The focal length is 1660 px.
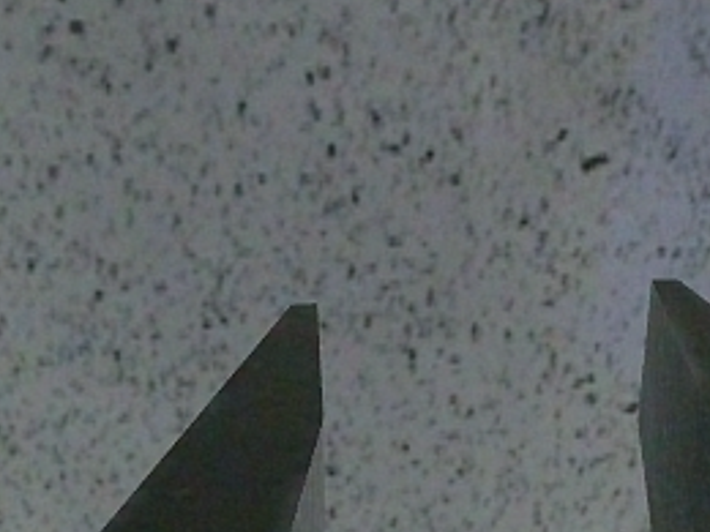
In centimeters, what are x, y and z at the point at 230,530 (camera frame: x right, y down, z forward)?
(-0.5, 1.1, 7.2)

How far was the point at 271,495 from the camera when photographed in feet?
0.246

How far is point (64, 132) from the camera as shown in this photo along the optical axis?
0.247 metres

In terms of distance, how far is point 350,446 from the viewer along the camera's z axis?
0.277m

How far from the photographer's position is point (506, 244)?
0.862 ft

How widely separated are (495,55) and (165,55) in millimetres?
49

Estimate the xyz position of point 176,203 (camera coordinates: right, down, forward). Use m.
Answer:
(-0.027, -0.010, 0.254)

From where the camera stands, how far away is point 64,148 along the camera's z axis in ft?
0.815

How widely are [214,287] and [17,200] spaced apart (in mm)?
33

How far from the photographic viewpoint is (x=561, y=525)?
288mm

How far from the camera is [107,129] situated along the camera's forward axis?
24.8cm

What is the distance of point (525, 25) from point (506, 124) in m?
0.016

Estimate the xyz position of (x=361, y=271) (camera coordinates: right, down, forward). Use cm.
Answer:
(0.1, 0.1, 26.2)

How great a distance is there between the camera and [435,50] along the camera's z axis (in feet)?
0.811

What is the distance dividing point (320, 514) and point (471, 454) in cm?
19.8

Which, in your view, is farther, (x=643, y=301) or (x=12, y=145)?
(x=643, y=301)

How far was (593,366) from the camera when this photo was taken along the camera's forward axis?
0.274 m

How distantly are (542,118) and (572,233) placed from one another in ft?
0.067
